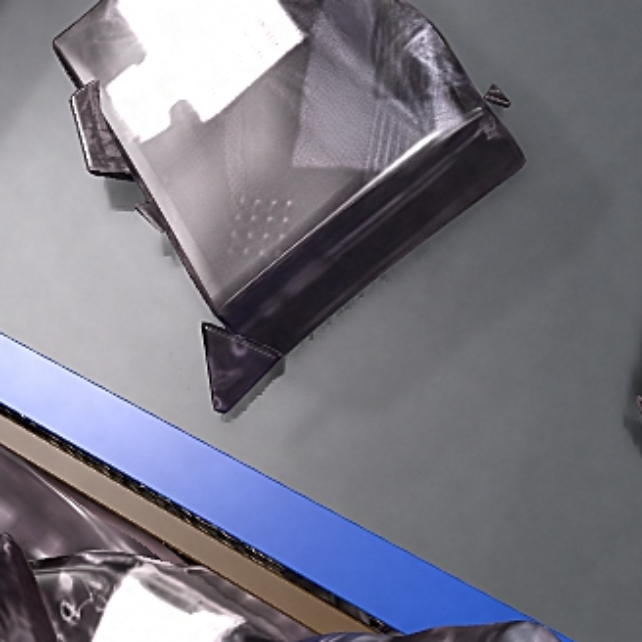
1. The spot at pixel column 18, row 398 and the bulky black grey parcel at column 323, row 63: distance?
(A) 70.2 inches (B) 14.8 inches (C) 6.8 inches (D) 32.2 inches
B
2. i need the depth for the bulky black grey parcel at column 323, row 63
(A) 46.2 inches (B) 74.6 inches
A
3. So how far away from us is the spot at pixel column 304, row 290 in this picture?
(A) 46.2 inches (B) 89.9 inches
A
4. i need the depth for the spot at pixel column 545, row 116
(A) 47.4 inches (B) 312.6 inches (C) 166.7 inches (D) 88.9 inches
A
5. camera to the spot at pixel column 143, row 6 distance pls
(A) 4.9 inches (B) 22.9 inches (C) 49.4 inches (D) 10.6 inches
C
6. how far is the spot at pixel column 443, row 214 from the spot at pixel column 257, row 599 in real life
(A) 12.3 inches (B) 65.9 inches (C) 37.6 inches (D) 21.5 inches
A
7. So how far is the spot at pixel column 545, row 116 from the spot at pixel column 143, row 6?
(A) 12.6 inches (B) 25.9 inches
A
